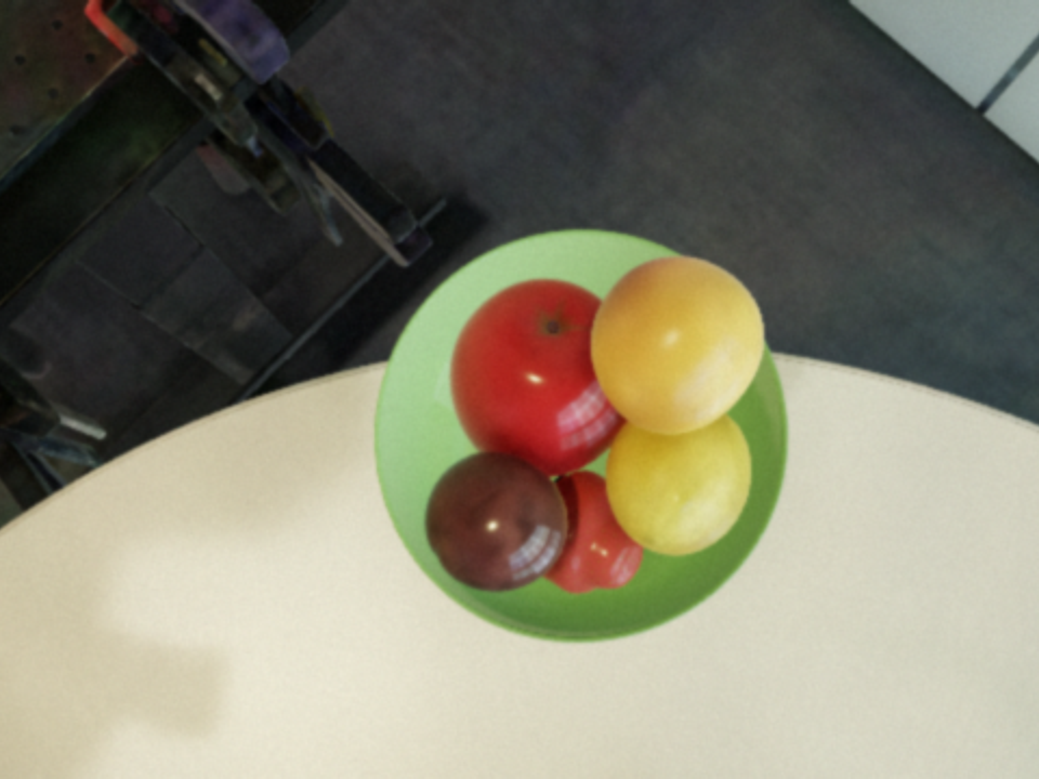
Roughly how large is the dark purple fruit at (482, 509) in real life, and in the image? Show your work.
Physical size ≈ 5.3 cm
Opposite edges: (444, 471), (545, 572)
Apparent size = √((545 − 444)² + (572 − 471)²) = 143 px
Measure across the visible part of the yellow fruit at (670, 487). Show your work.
Physical size ≈ 5.4 cm
Opposite edges: (606, 493), (750, 480)
Apparent size = √((750 − 606)² + (493 − 480)²) = 145 px
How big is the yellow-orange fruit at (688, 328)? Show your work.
Physical size ≈ 6.1 cm
Opposite edges: (612, 405), (737, 280)
Apparent size = √((737 − 612)² + (405 − 280)²) = 177 px
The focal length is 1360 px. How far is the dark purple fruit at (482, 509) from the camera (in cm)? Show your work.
Depth = focal length × physical size ÷ apparent size = 1360 × 5.3 ÷ 143 = 50.4 cm
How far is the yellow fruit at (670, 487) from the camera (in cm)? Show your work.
Depth = focal length × physical size ÷ apparent size = 1360 × 5.4 ÷ 145 = 50.6 cm
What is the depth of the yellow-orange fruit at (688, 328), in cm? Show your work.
Depth = focal length × physical size ÷ apparent size = 1360 × 6.1 ÷ 177 = 46.9 cm
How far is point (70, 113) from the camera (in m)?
0.666
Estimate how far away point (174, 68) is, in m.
0.633
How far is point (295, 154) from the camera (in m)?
0.714
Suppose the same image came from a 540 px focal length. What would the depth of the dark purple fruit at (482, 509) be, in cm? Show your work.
Depth = focal length × physical size ÷ apparent size = 540 × 5.3 ÷ 143 = 20.0 cm
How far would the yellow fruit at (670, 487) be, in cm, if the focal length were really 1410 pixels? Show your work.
Depth = focal length × physical size ÷ apparent size = 1410 × 5.4 ÷ 145 = 52.5 cm
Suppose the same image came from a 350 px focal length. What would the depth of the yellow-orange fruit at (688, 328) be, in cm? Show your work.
Depth = focal length × physical size ÷ apparent size = 350 × 6.1 ÷ 177 = 12.1 cm
